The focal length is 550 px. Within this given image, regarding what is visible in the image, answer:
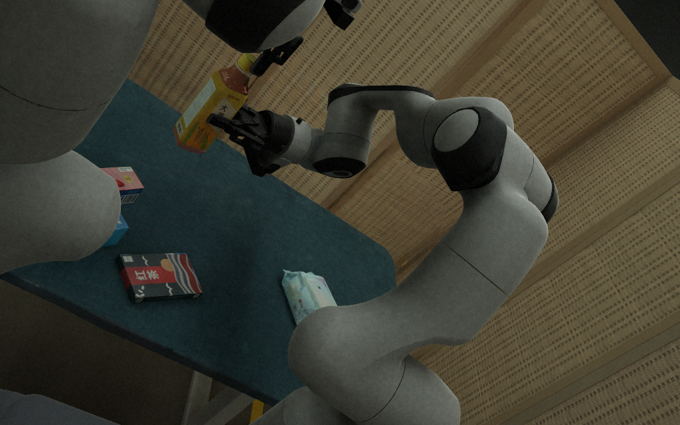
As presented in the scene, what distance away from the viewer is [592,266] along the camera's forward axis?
1.608 metres

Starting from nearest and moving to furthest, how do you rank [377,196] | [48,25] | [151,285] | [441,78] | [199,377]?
1. [48,25]
2. [151,285]
3. [441,78]
4. [199,377]
5. [377,196]

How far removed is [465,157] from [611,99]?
1.550 m

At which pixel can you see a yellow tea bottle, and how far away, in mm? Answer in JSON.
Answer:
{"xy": [193, 122], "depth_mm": 951}

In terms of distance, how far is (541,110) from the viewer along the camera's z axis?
1921 millimetres

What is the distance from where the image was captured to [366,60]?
1801mm

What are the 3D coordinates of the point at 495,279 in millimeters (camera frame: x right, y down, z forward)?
(183, 79, 646)

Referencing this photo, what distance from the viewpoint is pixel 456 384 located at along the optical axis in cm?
177.1

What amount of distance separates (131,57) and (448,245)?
432mm

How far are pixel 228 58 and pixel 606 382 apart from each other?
151.2 cm

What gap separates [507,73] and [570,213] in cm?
50.9

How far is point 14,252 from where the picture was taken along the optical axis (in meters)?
0.514

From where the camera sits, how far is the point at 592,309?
4.967ft

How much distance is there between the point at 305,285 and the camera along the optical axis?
48.81 inches

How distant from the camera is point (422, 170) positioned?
6.573ft

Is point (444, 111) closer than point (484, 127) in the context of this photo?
No

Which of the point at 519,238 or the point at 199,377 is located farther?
the point at 199,377

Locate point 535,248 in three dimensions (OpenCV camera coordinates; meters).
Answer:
(0.234, 0.043, 0.657)
